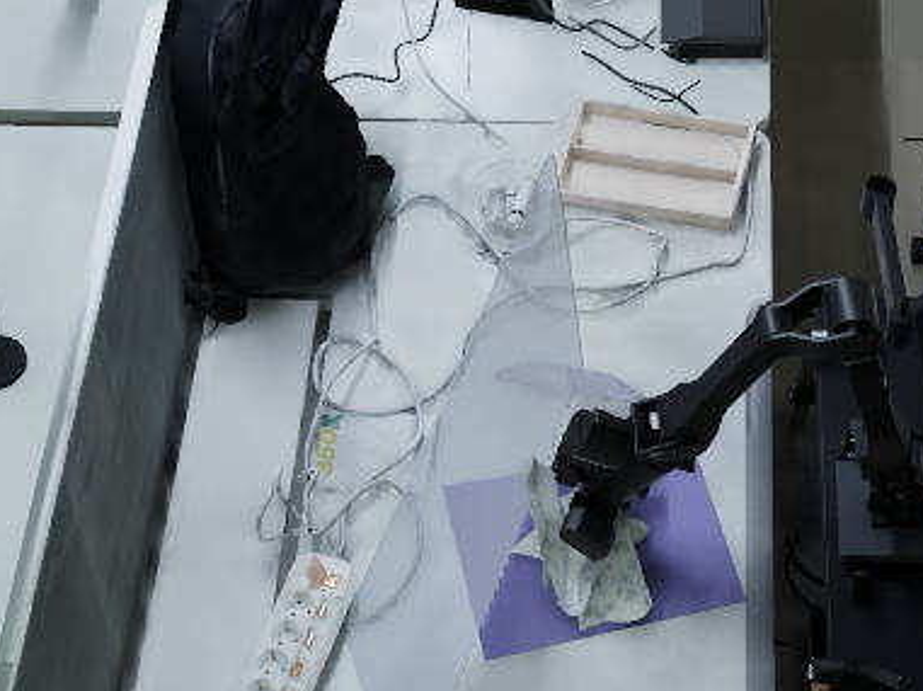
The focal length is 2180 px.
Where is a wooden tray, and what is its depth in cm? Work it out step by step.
Location: (689, 161)
Opposite edges: (547, 147), (745, 178)
Size in the image = sqrt((745 - 547)**2 + (178 - 147)**2) = 200 px
True size ~ 28.2 cm
Distance from the camera = focal length * true size / size in the image = 2180 * 28.2 / 200 = 307.4 cm
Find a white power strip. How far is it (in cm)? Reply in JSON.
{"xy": [296, 624], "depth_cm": 259.7}
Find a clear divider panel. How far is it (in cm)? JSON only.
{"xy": [449, 561], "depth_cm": 245.2}
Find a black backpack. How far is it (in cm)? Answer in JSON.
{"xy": [267, 112], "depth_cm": 273.7}
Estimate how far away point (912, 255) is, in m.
3.885
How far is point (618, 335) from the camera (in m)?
2.895
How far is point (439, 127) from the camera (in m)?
3.133
